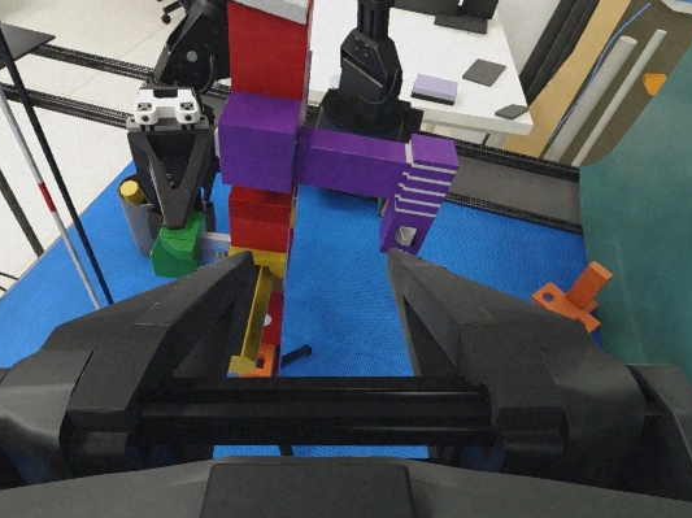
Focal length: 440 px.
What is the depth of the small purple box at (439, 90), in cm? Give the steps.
True span ≈ 9.0 cm
Edges: (414, 85), (456, 94)
Apparent span = sqrt((456 - 414)^2 + (94 - 85)^2) = 43 px
Distance = focal length * true span / apparent span = 440 * 9.0 / 43 = 92.1 cm
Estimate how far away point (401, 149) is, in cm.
18.2
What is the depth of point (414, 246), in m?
0.208
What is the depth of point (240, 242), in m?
0.230
